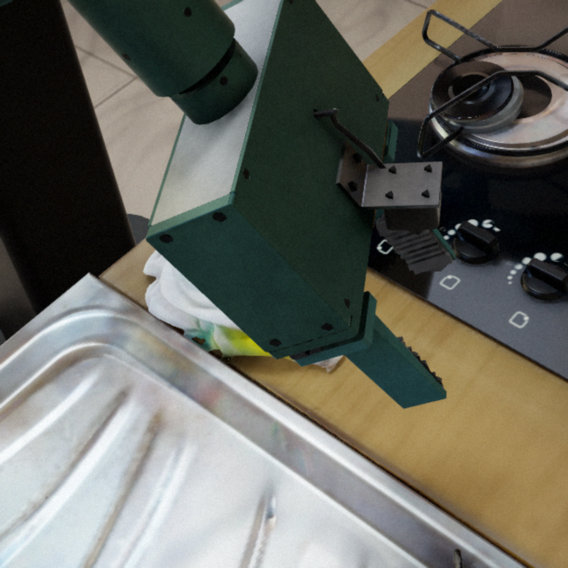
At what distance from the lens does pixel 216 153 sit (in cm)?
40.7

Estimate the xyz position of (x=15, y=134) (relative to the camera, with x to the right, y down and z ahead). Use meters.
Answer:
(-0.241, -0.134, 0.928)

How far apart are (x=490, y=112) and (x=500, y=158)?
0.119ft

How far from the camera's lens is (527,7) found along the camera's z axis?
940 millimetres

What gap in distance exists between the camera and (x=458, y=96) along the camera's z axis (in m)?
0.787

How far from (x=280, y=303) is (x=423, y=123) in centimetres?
39.5

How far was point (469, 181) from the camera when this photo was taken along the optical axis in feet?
2.627

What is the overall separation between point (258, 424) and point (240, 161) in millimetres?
310

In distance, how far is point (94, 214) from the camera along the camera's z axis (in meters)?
1.055

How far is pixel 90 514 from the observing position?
2.116 feet

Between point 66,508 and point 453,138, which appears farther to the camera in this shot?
point 453,138

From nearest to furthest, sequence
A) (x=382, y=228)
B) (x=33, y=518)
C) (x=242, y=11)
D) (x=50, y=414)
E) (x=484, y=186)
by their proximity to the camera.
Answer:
1. (x=242, y=11)
2. (x=382, y=228)
3. (x=33, y=518)
4. (x=50, y=414)
5. (x=484, y=186)

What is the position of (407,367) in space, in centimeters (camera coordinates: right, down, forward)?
(5.8, 3.9, 48.4)

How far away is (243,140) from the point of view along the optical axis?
0.400 m

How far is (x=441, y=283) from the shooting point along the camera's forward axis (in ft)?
2.414

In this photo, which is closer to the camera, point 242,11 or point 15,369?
point 242,11

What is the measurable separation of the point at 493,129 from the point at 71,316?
0.354 meters
